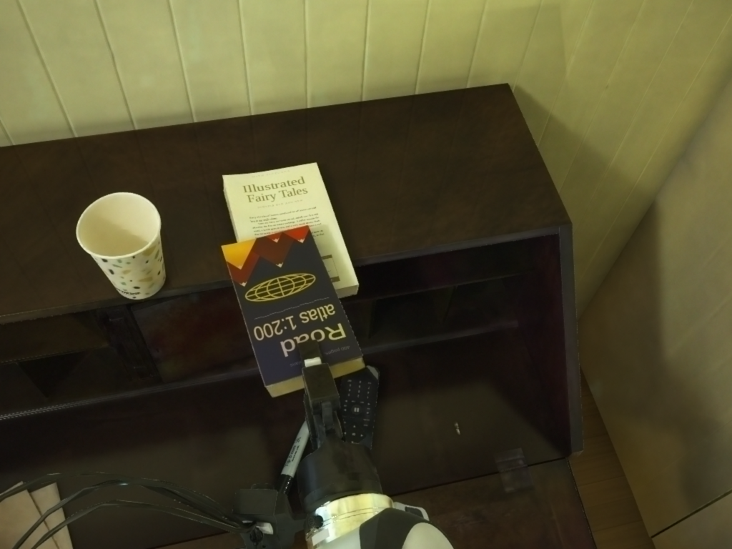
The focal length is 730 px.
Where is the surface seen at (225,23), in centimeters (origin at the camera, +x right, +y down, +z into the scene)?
(-17.8, -31.9, 92.5)

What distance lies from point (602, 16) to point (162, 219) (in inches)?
27.30

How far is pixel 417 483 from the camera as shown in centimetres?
103.0

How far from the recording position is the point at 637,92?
1233mm

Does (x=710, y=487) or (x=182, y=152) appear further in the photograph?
(x=710, y=487)

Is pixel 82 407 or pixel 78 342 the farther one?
pixel 82 407

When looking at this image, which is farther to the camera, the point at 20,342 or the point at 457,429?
the point at 457,429

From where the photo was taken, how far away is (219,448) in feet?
3.41

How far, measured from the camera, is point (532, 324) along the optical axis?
1113mm

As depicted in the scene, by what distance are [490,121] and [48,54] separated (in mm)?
596

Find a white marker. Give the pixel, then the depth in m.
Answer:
(299, 445), 1.030 m

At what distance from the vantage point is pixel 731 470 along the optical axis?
1430 mm

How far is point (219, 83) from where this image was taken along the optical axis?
100.5 centimetres

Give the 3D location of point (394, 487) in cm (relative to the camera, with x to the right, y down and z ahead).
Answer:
(4.1, 29.9, 102.5)

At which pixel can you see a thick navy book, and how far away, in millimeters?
(277, 295), 818 millimeters

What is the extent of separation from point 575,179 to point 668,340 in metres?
0.44

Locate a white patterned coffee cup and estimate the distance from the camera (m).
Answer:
(121, 221), 0.846 m

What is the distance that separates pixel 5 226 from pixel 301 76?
0.44m

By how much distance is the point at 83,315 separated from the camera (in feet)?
3.24

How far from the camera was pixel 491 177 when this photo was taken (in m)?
1.00
